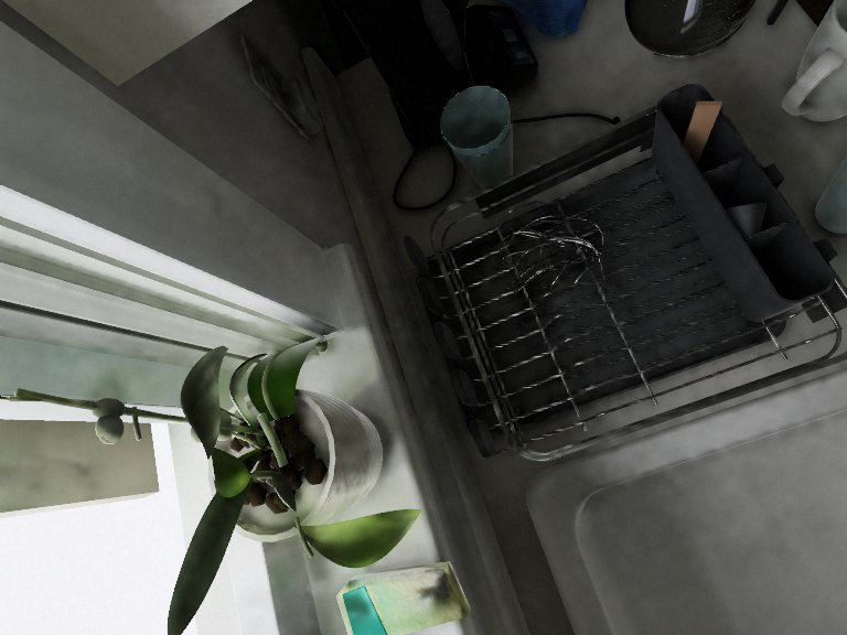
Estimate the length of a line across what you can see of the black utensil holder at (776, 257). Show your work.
True size ≈ 26.0 cm
Edge pixels: (674, 90), (802, 302)
Size in the image = √((802 - 674)² + (302 - 90)²) = 248 px
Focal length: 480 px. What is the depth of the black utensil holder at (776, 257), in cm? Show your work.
Distance from the camera = focal length · true size / size in the image = 480 · 26.0 / 248 = 50.3 cm
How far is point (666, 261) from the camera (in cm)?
61.5
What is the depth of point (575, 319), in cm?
63.5
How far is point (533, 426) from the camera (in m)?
0.63
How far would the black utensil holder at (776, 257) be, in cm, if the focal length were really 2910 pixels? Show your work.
Distance from the camera = focal length · true size / size in the image = 2910 · 26.0 / 248 = 305.1 cm
